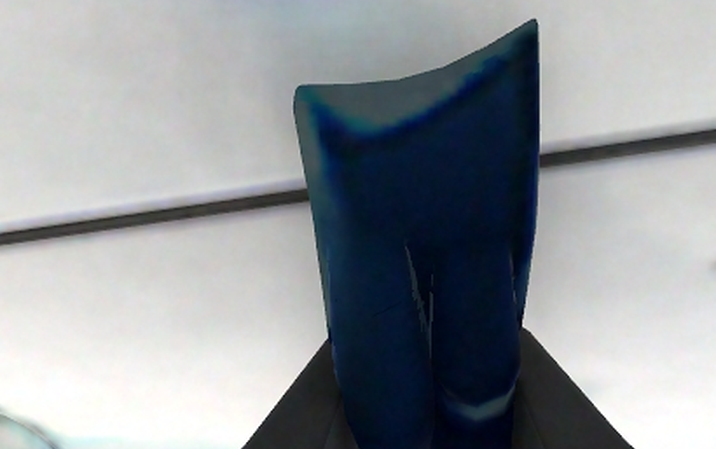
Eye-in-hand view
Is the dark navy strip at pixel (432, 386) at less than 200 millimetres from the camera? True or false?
True
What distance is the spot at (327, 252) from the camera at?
92 millimetres
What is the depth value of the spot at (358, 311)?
88 millimetres
